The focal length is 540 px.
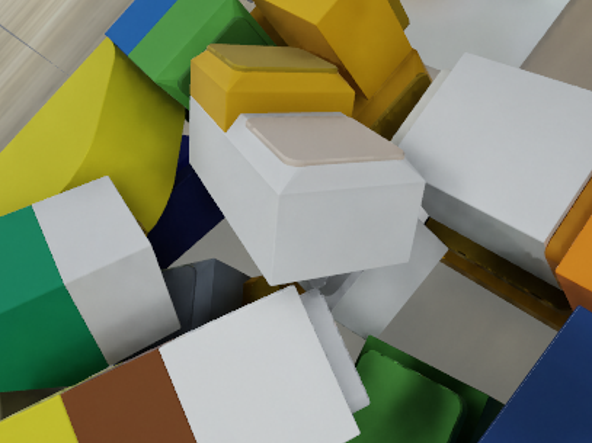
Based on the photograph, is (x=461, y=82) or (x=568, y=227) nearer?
(x=568, y=227)

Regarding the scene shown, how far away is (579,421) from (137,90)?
0.472 ft

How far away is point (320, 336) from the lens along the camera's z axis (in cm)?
11.3

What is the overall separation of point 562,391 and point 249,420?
5.7 cm

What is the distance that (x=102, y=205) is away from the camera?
13.7cm

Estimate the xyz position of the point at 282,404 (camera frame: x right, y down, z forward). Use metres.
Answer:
(-0.002, 0.035, 0.108)

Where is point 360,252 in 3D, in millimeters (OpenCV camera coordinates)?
(13, 6, 108)

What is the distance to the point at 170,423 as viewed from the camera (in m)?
0.107

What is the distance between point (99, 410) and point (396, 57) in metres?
0.110

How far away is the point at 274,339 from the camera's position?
110 millimetres

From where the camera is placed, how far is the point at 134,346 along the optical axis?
142mm

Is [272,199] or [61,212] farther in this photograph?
[61,212]

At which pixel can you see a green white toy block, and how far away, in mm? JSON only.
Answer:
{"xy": [74, 302], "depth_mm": 124}

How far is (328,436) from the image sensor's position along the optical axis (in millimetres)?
108

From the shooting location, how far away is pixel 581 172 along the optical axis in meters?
0.097

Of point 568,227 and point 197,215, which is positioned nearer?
point 568,227

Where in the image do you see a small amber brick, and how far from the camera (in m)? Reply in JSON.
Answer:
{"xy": [367, 42], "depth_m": 0.135}

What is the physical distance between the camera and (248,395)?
0.354 feet

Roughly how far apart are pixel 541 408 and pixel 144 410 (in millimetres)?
71
